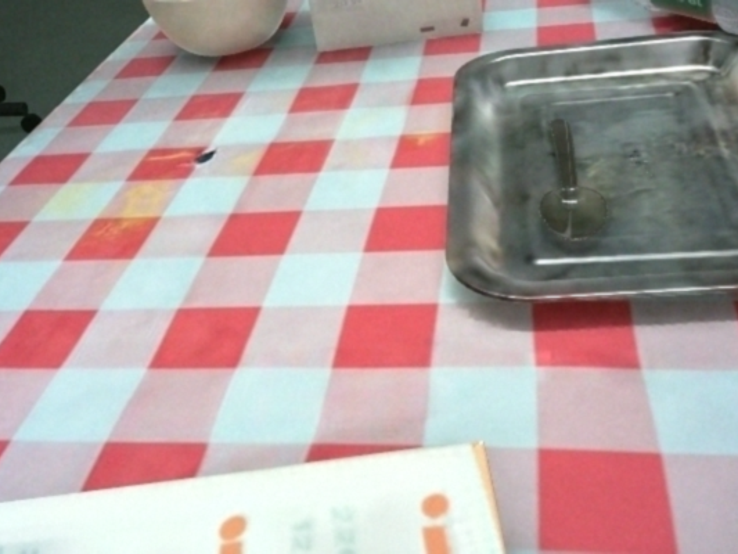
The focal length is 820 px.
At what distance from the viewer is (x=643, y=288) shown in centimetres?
31.3

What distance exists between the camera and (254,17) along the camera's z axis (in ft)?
1.971

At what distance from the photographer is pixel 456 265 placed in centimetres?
34.4

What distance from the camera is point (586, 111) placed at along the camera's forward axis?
0.467 m

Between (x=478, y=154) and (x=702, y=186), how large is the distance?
0.111 metres

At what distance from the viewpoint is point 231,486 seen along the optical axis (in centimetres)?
23.4

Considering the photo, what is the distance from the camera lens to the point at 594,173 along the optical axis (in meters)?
0.411

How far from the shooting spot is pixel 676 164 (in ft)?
1.334

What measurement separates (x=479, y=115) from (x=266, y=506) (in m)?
0.293

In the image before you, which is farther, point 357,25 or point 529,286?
point 357,25

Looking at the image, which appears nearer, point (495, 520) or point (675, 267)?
point (495, 520)

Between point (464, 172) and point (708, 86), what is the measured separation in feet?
0.570

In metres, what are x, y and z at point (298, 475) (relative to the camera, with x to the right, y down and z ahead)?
(-0.020, 0.057, 0.234)

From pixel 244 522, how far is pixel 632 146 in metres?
0.300

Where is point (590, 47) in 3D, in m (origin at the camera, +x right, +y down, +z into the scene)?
(0.137, -0.142, 0.502)

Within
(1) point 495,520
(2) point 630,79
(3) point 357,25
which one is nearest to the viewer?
(1) point 495,520

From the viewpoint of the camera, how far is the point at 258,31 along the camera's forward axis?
2.013ft
